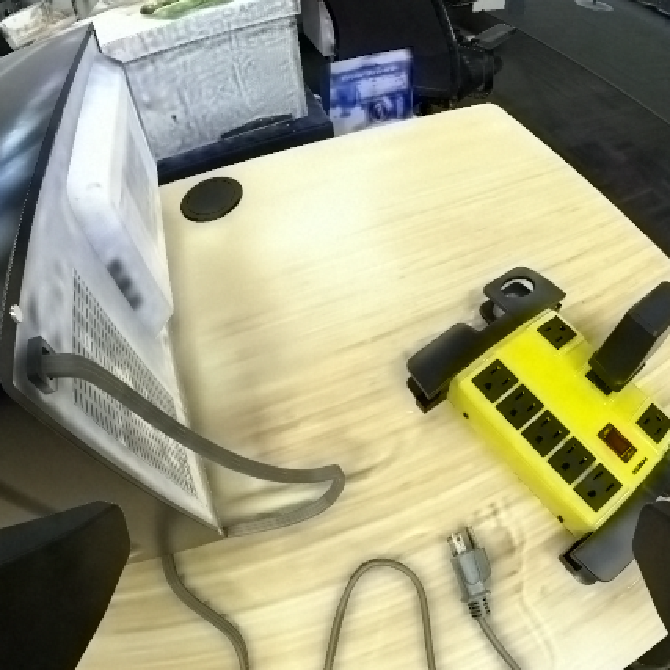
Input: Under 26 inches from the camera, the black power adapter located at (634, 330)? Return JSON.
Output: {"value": true}
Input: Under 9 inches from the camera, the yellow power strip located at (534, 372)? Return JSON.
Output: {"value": false}
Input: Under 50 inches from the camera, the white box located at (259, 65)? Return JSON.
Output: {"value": true}
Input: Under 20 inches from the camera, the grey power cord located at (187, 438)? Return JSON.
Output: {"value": true}
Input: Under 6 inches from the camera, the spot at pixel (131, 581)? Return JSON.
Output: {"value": false}
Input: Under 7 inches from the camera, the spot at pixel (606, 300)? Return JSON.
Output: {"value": false}
